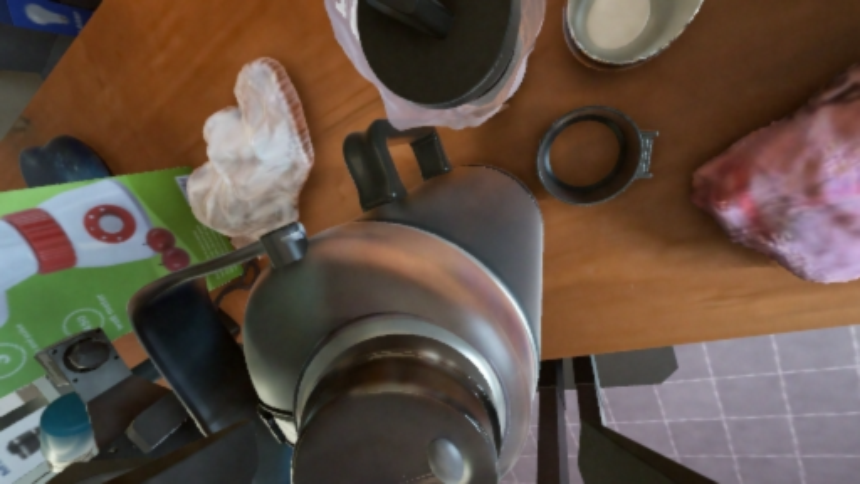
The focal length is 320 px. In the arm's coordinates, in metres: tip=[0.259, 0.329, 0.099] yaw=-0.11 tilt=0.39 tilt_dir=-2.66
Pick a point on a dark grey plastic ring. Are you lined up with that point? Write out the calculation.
Dark grey plastic ring: pixel (622, 172)
Spot straight below the gripper: (440, 383)
Error right in the image ≈ 0.086 m
Error up in the image ≈ 0.038 m
Image right, in the arm's axes = (cos(yaw), sin(yaw)) = (cos(-0.11), sin(-0.11)) = (0.994, -0.110)
Image up, in the arm's axes = (-sin(yaw), cos(yaw)) = (0.110, 0.994)
Move = error right · image right + error up · image up = 0.086 · (0.994, -0.110) + 0.038 · (0.110, 0.994) = (0.090, 0.028) m
New position = tip + move = (0.259, 0.329) + (0.090, 0.028) = (0.349, 0.357) m
Distance to move = √(0.090² + 0.028²) = 0.094 m
Lined up (within 0.02 m)? 0.094 ≥ 0.02, so no
